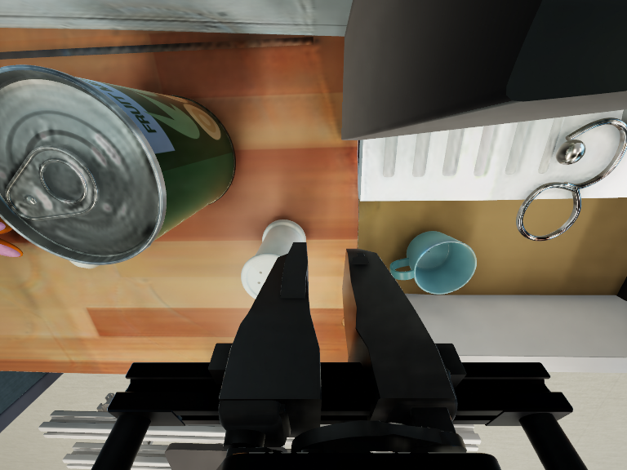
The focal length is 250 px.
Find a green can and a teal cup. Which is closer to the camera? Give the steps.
Green can: at (170, 143), depth ≈ 9.2 cm
Teal cup: at (442, 266), depth ≈ 28.2 cm
Depths: 9.2 < 28.2
Closer: green can
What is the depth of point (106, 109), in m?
0.077
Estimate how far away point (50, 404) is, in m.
1.130
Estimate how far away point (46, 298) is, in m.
0.204
